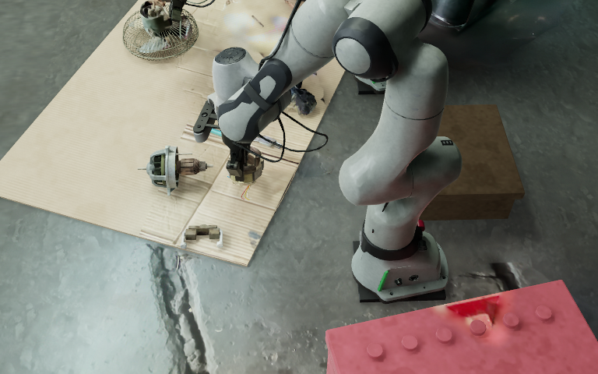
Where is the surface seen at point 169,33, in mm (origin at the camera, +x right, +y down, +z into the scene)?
(-379, -449, 2250)

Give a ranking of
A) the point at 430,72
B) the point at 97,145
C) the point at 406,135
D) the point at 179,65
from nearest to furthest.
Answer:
1. the point at 430,72
2. the point at 406,135
3. the point at 97,145
4. the point at 179,65

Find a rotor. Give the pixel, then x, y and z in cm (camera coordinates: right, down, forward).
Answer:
[165,171], at (-32.5, -3.9, 187.5)

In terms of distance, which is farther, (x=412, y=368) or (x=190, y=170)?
(x=190, y=170)

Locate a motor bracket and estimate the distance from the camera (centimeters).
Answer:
(209, 229), 184.3 centimeters

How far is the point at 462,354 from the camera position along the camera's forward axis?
1368mm

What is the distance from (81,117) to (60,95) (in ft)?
0.374

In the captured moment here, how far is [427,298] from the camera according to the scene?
1759 millimetres

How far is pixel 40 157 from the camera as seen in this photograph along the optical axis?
201.2cm

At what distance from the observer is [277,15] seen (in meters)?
2.444

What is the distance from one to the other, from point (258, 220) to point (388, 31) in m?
0.754

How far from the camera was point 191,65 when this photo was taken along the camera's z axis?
7.450ft

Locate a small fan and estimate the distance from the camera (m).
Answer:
(154, 19), 2.195 m

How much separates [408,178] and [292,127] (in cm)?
68.0

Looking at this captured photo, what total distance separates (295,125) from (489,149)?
52.8 centimetres

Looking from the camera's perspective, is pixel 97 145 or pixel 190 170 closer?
pixel 190 170

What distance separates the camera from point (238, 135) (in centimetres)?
157.5

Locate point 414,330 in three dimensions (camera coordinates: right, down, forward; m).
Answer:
(0.210, 0.261, 1.398)

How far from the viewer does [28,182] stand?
1.953 meters

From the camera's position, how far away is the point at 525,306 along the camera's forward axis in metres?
1.436
